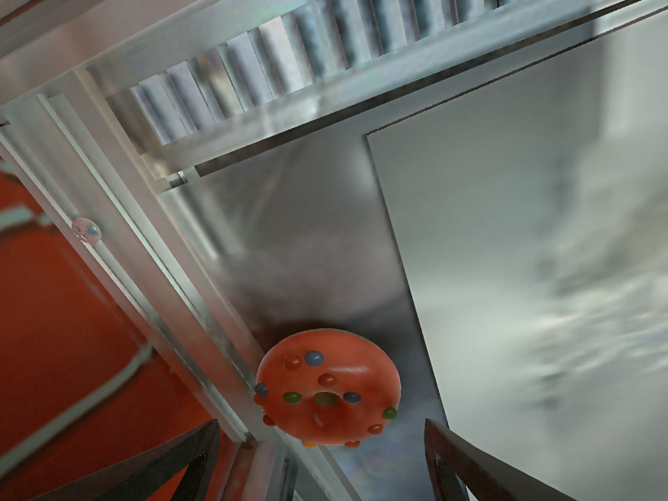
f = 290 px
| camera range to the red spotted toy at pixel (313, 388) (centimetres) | 11.7 |
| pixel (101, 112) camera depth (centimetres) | 10.2 |
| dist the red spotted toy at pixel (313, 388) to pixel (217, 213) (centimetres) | 8.2 |
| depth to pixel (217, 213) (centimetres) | 11.4 |
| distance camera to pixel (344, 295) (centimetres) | 12.6 |
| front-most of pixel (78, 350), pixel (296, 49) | pixel (296, 49) |
